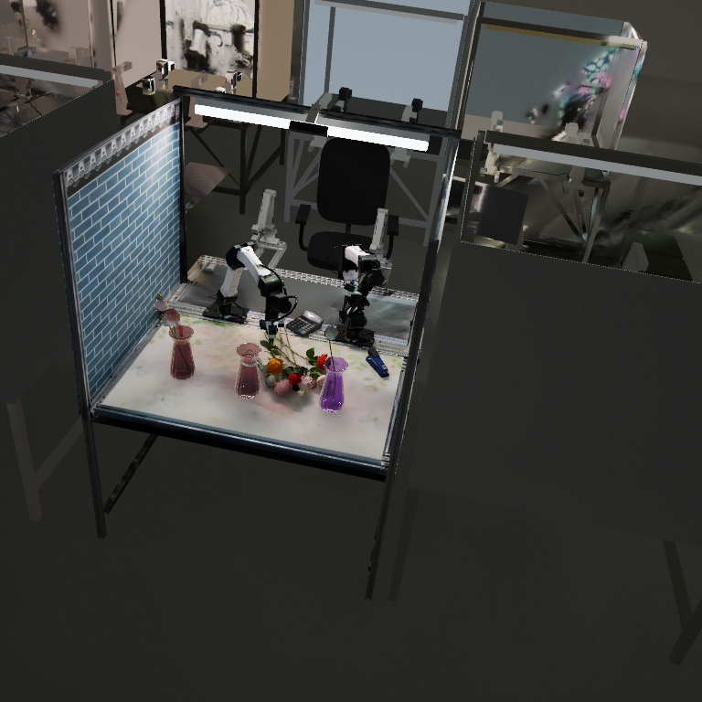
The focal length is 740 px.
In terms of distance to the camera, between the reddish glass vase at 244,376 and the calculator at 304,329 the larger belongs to the calculator.
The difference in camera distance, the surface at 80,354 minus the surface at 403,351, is -0.67m.
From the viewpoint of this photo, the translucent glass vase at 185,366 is 2.98m away.
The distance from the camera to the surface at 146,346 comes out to 3.20m.
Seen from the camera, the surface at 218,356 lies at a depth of 3.20m.
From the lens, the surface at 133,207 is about 2.96m away.
